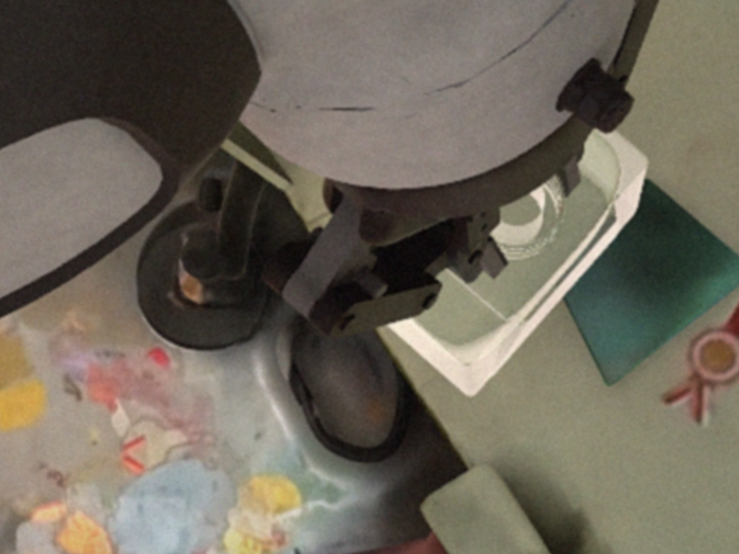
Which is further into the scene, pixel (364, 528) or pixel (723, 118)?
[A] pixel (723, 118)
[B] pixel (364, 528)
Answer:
B
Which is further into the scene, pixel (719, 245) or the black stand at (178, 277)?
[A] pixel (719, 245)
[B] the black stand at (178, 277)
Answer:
B
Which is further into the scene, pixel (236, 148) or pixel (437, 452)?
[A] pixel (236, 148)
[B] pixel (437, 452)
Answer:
B
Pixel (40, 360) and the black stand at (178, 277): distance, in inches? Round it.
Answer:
4 inches
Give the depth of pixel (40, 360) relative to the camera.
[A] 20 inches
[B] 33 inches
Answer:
B
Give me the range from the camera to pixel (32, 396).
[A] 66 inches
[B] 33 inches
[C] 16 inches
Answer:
B
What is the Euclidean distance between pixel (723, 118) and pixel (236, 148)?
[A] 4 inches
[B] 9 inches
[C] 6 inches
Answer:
B
